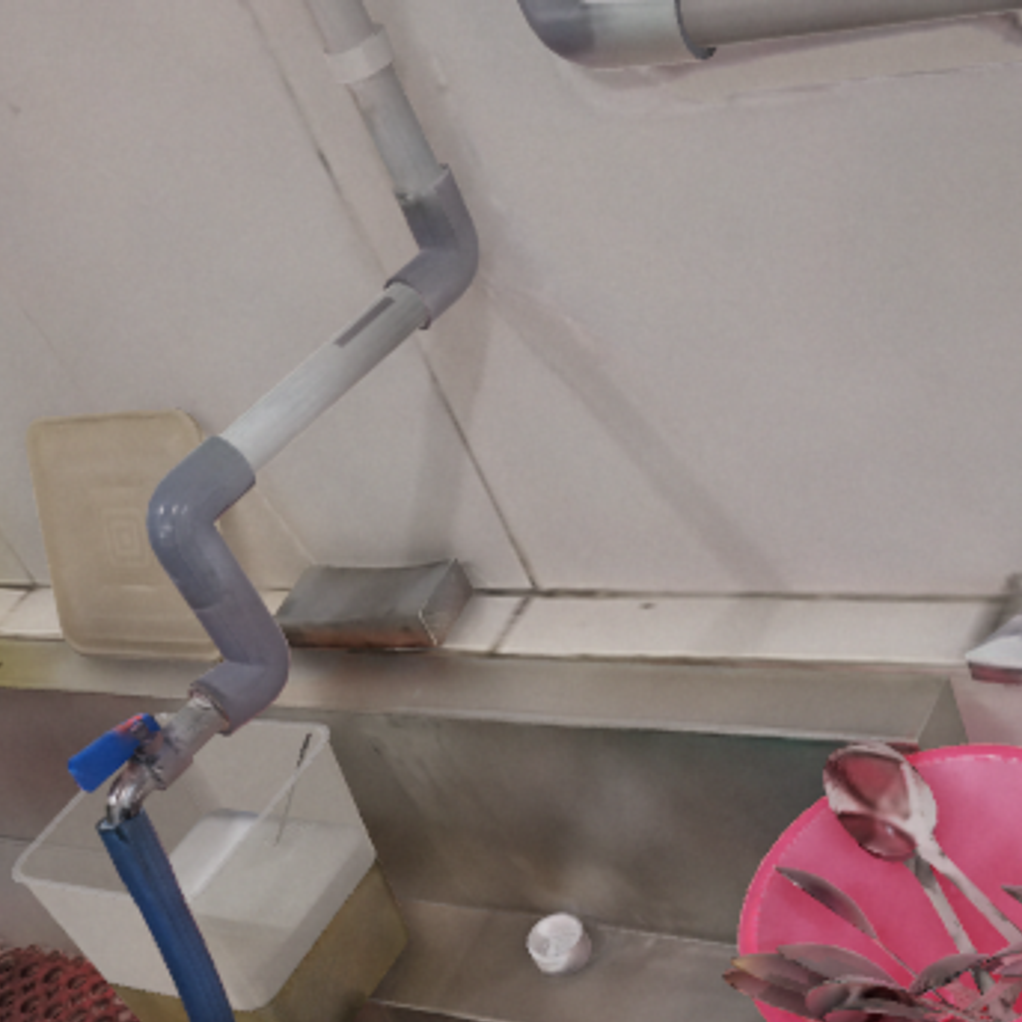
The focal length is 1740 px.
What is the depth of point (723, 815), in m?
0.84
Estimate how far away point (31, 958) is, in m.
1.13
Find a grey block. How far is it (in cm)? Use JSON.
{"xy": [420, 610], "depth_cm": 90.8}
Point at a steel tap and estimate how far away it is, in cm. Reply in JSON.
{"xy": [170, 762], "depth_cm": 69.8}
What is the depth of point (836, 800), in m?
0.73
